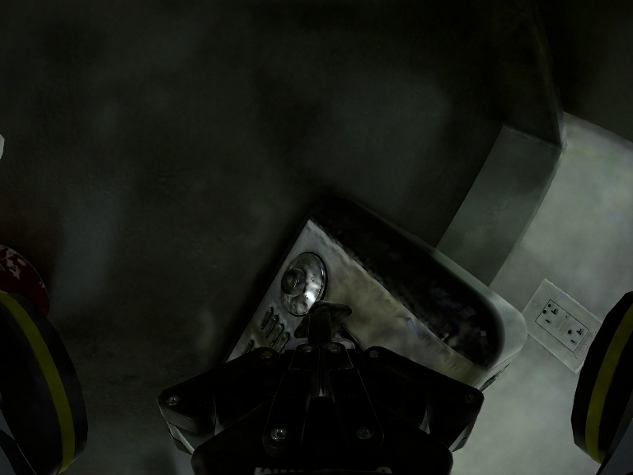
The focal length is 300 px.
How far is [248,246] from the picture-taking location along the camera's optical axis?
24.6cm

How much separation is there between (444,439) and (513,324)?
0.143 metres

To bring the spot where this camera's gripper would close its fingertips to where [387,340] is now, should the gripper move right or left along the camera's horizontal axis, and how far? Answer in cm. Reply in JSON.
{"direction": "right", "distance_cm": 4.0}

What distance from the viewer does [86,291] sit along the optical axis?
18.3 centimetres

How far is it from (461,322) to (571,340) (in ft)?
0.885

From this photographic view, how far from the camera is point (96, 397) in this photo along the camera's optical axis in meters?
0.231

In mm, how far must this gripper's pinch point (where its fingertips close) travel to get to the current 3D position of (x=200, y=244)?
111

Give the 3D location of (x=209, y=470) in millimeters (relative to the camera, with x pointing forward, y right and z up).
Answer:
(67, -31, -68)

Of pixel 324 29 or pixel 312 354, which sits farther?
pixel 324 29

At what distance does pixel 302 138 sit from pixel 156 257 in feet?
0.467

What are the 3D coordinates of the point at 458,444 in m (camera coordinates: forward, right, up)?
(0.091, 0.056, -0.081)

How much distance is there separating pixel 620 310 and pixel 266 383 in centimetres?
13.3

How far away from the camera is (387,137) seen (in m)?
0.265

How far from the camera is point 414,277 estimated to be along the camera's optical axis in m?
0.174

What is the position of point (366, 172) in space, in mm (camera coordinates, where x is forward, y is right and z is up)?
(274, 46, 60)

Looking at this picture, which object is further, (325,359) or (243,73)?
(243,73)

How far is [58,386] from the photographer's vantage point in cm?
1.6

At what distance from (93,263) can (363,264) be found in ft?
0.631

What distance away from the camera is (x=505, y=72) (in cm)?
24.0

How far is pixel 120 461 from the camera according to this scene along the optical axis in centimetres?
30.4

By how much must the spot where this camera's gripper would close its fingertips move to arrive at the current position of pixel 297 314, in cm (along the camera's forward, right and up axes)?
(4.2, -1.6, -0.3)

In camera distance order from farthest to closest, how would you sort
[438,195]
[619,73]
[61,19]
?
[438,195] → [619,73] → [61,19]

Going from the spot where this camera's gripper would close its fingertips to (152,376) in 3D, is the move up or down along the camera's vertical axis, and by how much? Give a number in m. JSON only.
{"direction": "down", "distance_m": 0.088}

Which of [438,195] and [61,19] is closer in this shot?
[61,19]

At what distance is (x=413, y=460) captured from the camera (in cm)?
7.1

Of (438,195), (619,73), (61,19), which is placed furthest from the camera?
(438,195)

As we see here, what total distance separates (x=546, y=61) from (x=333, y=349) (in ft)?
0.938
